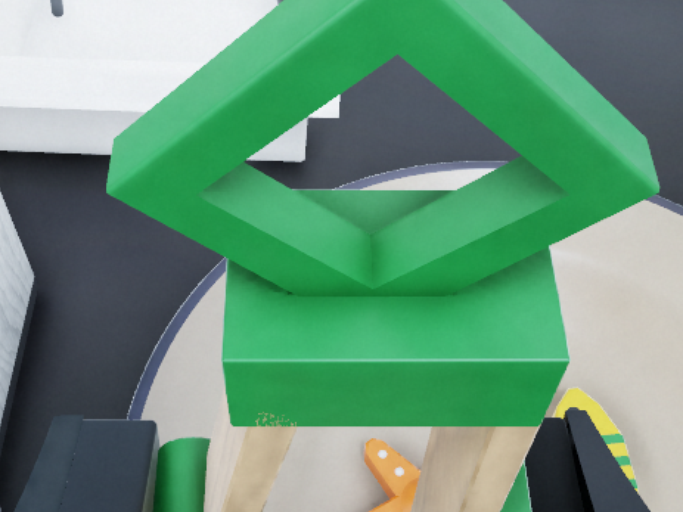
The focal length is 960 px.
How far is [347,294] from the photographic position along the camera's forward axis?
7.1 cm

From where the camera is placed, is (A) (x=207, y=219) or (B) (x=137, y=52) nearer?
(A) (x=207, y=219)

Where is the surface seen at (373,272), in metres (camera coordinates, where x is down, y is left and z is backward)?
(0.001, -0.002, -0.071)

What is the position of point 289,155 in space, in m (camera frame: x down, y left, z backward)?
(-0.040, 0.021, -0.382)

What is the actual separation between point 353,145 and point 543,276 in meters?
0.32

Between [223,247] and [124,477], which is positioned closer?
[223,247]

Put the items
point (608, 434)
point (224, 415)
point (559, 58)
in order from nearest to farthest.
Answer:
point (559, 58) < point (224, 415) < point (608, 434)

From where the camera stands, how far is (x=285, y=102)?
5.4 centimetres

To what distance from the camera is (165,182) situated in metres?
0.06

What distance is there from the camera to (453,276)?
6.9 cm

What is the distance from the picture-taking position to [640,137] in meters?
0.06

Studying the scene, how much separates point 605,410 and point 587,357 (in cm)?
1.9

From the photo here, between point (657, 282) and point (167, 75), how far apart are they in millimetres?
174

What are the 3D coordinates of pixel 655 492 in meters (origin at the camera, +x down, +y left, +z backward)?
(0.069, -0.092, -0.285)

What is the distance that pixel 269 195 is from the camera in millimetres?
66

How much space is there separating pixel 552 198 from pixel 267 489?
41mm

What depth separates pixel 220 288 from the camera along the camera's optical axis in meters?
0.29

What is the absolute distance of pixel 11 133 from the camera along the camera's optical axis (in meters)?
0.37

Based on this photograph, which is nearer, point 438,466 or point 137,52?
point 438,466

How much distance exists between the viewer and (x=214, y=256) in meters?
0.36

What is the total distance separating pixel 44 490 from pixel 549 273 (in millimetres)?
70

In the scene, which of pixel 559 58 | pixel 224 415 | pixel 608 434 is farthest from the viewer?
pixel 608 434
